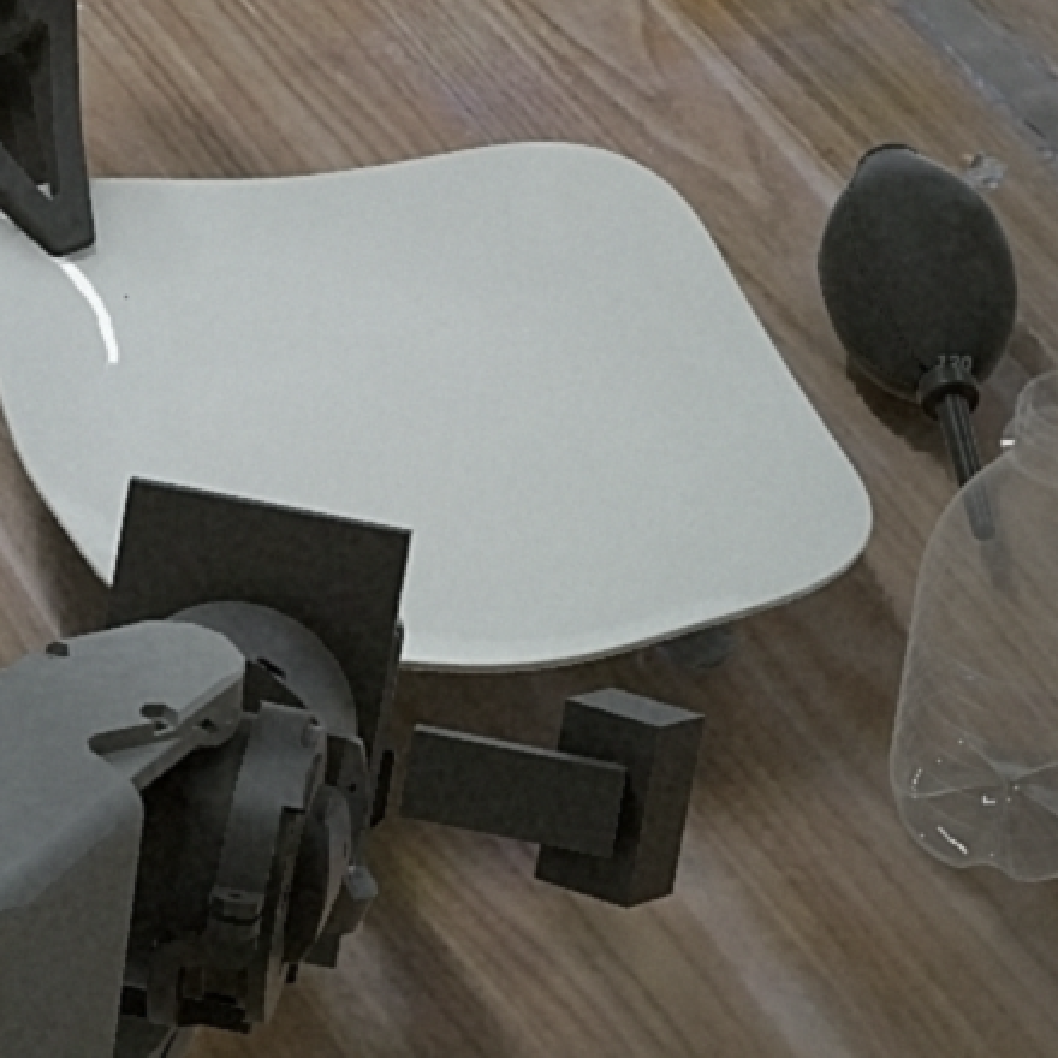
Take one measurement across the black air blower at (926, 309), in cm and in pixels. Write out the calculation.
Real span ≈ 5.3 cm
Edge pixels: (858, 366), (1007, 243)
Span in the image = √((1007 - 858)² + (366 - 243)²) = 193 px
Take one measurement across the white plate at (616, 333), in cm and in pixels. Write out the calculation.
Real span ≈ 21.3 cm
Edge pixels: (14, 449), (797, 383)
Span in the image = √((797 - 14)² + (449 - 383)²) = 786 px
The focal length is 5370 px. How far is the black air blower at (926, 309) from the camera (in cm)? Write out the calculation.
Depth = focal length · real span / span in the image = 5370 · 5.3 / 193 = 147.5 cm
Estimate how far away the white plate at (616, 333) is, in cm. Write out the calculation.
Depth = focal length · real span / span in the image = 5370 · 21.3 / 786 = 145.5 cm
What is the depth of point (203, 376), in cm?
142.1
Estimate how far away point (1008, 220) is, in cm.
154.7
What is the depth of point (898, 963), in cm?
130.3
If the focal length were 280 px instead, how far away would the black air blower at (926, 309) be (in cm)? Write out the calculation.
Depth = focal length · real span / span in the image = 280 · 5.3 / 193 = 7.7 cm
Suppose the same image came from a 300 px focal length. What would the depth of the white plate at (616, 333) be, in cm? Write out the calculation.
Depth = focal length · real span / span in the image = 300 · 21.3 / 786 = 8.1 cm
